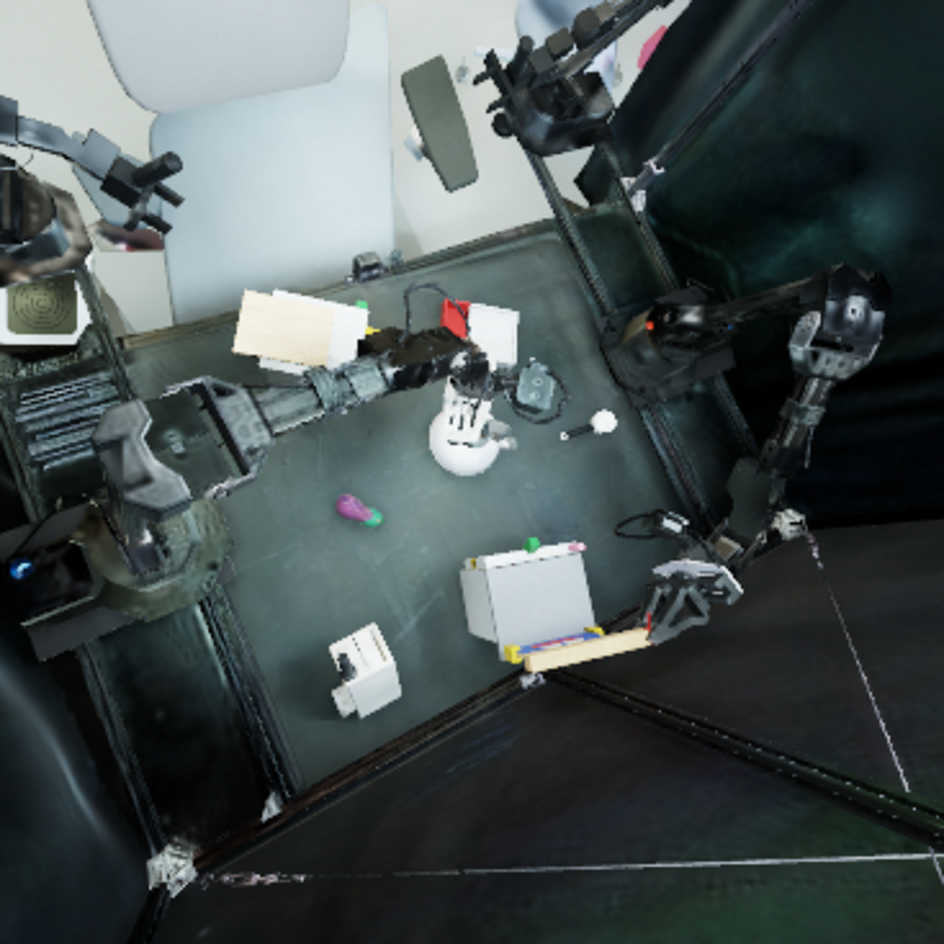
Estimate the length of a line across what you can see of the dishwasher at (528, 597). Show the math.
True size ≈ 19.8 cm
Edge pixels: (468, 618), (586, 579)
Size in the image = √((586 - 468)² + (618 - 579)²) = 124 px
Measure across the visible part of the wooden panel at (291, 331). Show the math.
True size ≈ 12.3 cm
Edge pixels: (239, 321), (330, 339)
Size in the image = √((330 - 239)² + (339 - 321)²) = 93 px
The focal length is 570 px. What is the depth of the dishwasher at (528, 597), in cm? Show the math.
Depth = focal length · true size / size in the image = 570 · 19.8 / 124 = 91.0 cm
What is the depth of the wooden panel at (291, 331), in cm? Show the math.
Depth = focal length · true size / size in the image = 570 · 12.3 / 93 = 75.4 cm
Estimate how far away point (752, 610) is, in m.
0.851
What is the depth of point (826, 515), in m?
1.057
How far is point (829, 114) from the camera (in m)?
0.822
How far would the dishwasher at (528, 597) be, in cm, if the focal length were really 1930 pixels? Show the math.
Depth = focal length · true size / size in the image = 1930 · 19.8 / 124 = 308.2 cm
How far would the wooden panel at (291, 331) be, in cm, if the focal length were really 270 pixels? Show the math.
Depth = focal length · true size / size in the image = 270 · 12.3 / 93 = 35.7 cm
